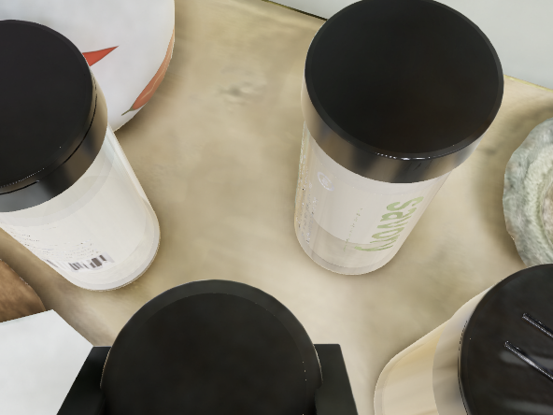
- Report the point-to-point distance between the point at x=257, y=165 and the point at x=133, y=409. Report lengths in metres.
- 0.163 m.
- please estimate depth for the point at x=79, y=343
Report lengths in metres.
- 0.203 m.
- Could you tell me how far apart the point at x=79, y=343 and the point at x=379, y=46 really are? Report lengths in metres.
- 0.148 m.
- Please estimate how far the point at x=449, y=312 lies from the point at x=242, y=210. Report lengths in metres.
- 0.096 m.
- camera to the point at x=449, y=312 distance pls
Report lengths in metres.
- 0.224 m.
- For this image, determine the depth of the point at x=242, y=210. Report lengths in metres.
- 0.240 m.
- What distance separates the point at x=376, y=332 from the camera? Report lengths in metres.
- 0.220 m.
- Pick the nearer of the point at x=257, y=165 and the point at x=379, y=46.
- The point at x=379, y=46.
